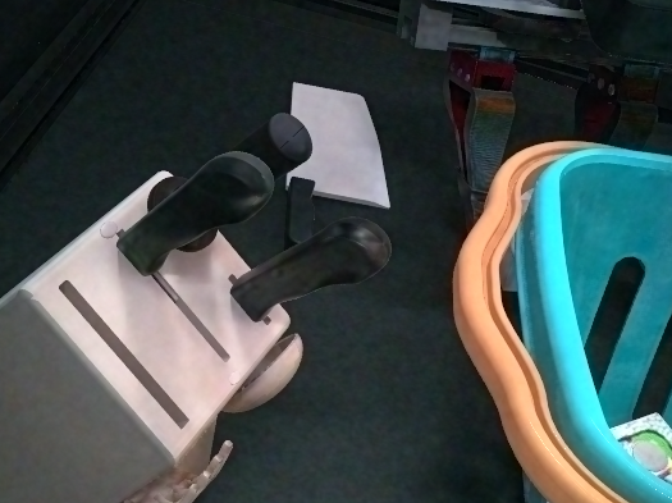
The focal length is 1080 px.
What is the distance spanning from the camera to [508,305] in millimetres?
529

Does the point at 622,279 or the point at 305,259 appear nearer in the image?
the point at 305,259

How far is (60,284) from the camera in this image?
293 millimetres

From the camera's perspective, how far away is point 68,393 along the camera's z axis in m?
0.296

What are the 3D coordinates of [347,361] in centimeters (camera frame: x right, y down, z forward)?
(0.5, 4.9, 47.8)

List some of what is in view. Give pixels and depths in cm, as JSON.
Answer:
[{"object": "kitchen knife", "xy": [147, 242], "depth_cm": 30.0}]

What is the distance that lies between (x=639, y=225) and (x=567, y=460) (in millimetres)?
155

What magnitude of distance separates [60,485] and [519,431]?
13.6 centimetres

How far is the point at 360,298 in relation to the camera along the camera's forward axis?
51.1 cm

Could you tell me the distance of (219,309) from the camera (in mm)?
323

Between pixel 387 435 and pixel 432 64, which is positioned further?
pixel 432 64

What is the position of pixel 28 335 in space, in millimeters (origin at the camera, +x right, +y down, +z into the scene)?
(-83, 23, 291)

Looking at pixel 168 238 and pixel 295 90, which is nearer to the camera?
pixel 168 238

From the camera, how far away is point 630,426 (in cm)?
44.5

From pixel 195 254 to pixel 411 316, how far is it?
0.661 feet

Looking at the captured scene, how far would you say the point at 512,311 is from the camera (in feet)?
1.725

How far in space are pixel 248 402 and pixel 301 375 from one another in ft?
0.434

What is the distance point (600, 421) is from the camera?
0.973ft
